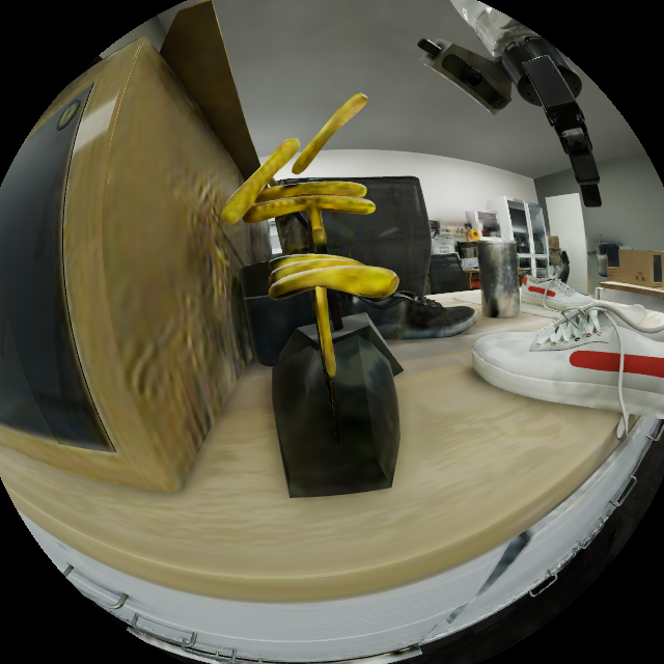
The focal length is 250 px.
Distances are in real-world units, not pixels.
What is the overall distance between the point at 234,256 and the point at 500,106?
1.346 ft

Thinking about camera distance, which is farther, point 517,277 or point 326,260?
point 517,277

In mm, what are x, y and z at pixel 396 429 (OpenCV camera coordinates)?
(44, 66, 158)

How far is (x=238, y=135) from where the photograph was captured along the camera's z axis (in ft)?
0.829

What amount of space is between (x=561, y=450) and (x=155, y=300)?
275 millimetres

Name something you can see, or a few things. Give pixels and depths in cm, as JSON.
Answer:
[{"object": "white red sneaker", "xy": [609, 359], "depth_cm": 10.1}, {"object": "cabinet drawer", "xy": [520, 541], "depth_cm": 8.8}, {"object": "silver metal cylinder", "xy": [501, 294], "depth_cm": 40.7}]

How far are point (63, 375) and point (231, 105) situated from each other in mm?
303

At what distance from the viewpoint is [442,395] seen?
0.200m

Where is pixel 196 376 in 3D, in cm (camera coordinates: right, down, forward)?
(-10.9, 3.6, 17.9)

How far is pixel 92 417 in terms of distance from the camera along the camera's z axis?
9.4 centimetres

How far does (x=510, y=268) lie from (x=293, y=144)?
437mm

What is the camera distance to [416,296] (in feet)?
1.199

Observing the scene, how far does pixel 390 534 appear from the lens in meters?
0.085

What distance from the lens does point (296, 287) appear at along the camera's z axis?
0.116 meters

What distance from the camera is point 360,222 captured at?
17.47 inches

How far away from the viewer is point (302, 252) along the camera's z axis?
17.54 inches

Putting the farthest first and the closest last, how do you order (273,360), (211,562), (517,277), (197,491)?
(517,277) → (273,360) → (197,491) → (211,562)

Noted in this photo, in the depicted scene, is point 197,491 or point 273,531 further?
point 197,491
